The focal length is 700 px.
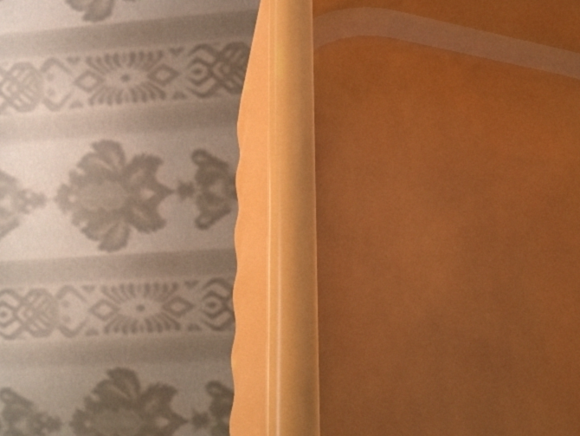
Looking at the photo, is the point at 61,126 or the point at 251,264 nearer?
the point at 251,264

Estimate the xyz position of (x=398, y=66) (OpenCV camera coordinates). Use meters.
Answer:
(0.028, -0.039, 0.180)

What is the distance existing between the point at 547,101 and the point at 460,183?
43 mm

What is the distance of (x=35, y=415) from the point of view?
43.9cm

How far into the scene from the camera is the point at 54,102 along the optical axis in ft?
1.408

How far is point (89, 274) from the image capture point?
43.1 cm

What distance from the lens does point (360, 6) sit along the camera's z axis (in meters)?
0.175

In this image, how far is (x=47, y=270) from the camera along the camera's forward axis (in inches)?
17.10

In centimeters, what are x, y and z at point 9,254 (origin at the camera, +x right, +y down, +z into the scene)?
(-17.5, 2.3, 43.7)

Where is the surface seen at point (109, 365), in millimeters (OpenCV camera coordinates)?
(-111, 91, 431)

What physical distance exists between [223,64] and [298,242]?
0.349m

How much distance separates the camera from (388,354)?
0.152m

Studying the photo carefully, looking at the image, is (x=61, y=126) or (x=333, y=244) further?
(x=61, y=126)

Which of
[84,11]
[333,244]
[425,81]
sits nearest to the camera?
[333,244]

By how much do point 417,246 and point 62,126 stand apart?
0.321m

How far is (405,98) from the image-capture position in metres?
0.177

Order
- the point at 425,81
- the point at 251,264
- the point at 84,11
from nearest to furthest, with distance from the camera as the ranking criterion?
the point at 251,264 < the point at 425,81 < the point at 84,11

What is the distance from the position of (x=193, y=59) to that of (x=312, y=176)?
34.9cm

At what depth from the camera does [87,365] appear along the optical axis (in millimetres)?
433

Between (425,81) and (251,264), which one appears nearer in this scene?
(251,264)

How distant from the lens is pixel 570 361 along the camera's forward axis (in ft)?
0.549

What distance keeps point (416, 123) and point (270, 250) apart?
0.104 m
